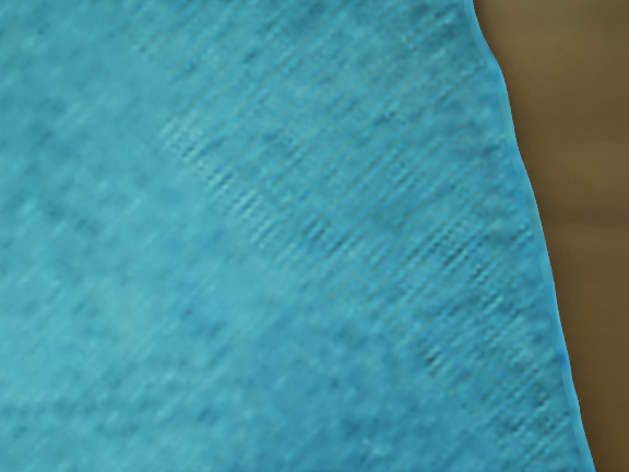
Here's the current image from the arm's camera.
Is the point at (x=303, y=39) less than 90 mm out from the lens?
No.
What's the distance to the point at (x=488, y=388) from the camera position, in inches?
Depth: 6.6 in.
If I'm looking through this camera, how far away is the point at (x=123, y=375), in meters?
Roughly 0.167 m.
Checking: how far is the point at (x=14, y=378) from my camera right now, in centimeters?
Looks like 16.7 cm.
